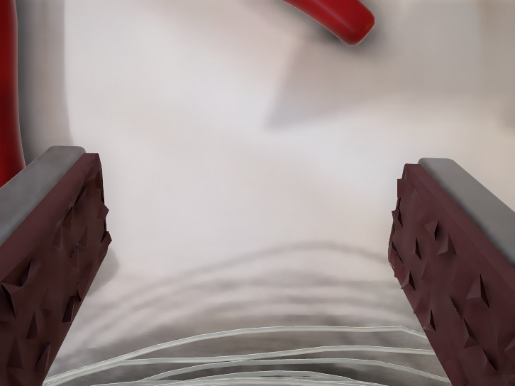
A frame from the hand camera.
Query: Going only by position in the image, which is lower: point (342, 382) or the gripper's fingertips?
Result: point (342, 382)
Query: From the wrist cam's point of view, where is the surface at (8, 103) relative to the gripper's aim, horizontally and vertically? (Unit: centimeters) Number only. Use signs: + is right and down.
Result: (-5.1, -0.8)
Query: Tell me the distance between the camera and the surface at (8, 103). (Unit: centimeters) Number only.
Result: 10.5
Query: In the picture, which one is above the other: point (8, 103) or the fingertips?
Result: point (8, 103)
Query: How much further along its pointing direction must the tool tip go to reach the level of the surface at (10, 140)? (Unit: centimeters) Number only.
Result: 3.1
